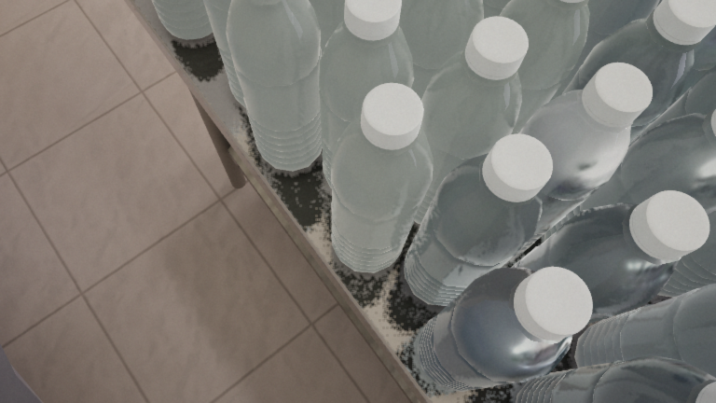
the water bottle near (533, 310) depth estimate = 8.6 inches
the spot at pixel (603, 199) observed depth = 13.7 inches
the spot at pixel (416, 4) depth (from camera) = 12.3 inches
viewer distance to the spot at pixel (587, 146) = 11.0 inches
